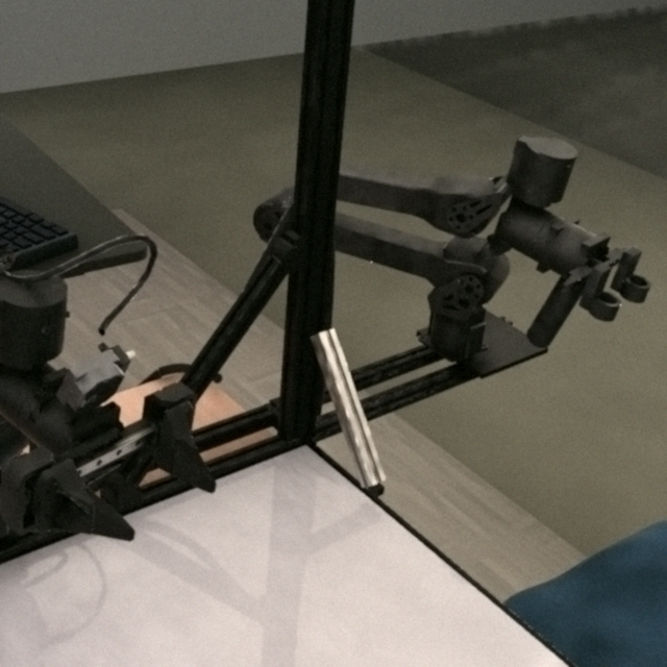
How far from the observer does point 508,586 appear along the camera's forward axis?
7.093 ft

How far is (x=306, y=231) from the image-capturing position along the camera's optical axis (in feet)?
3.515

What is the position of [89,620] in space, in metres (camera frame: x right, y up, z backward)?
(-0.216, -0.253, -0.970)

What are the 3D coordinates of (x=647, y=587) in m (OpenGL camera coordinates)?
(0.390, -0.315, -1.366)

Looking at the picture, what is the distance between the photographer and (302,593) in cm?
102.1

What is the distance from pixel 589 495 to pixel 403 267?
1281mm

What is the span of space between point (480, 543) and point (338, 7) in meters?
1.511

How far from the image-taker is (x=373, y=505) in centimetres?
113.8

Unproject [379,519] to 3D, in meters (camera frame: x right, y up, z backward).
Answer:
(0.047, -0.190, -1.121)

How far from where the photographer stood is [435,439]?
2568 mm

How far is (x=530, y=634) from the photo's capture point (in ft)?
3.311

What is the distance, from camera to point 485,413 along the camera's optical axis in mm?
2679

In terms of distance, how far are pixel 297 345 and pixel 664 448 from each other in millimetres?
1710

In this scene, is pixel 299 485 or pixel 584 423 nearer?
pixel 299 485

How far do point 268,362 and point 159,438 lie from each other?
6.196 ft

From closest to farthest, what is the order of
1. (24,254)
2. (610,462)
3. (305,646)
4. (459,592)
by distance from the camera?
(305,646) → (459,592) → (24,254) → (610,462)

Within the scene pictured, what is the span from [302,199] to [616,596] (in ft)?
2.198

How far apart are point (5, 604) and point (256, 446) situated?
320mm

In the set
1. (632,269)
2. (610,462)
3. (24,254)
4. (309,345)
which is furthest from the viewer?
(610,462)

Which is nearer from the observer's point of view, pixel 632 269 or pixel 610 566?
pixel 632 269

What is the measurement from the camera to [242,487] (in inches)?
45.15

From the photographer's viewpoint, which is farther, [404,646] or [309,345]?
[309,345]

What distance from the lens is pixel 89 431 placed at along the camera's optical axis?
0.872m
